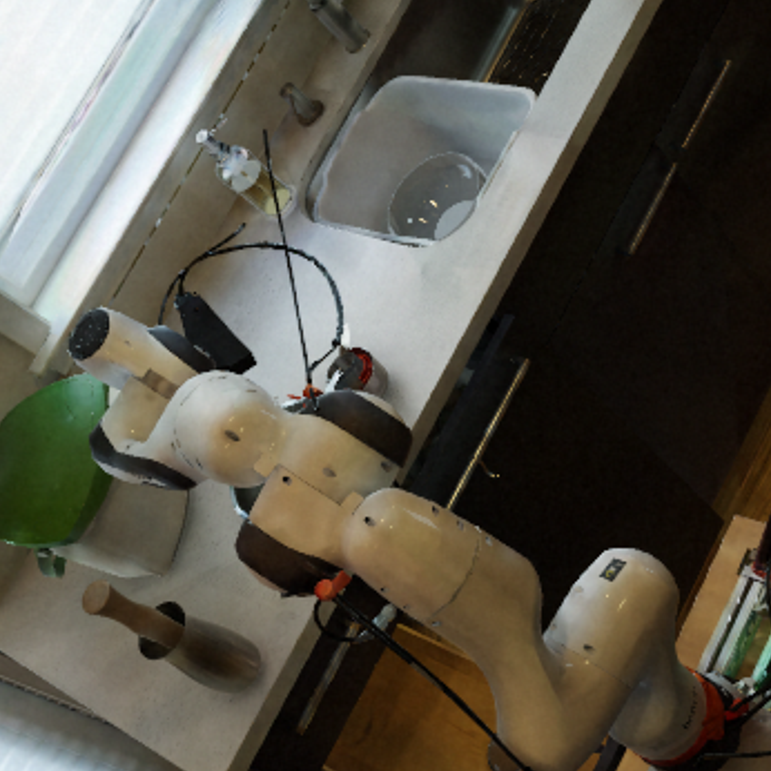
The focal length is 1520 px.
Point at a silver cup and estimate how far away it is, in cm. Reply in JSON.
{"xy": [203, 645], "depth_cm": 201.5}
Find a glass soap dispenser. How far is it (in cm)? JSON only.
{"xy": [241, 161], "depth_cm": 241.4}
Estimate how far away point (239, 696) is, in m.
2.10
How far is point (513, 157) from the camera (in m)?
2.28
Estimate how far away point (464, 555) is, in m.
1.46
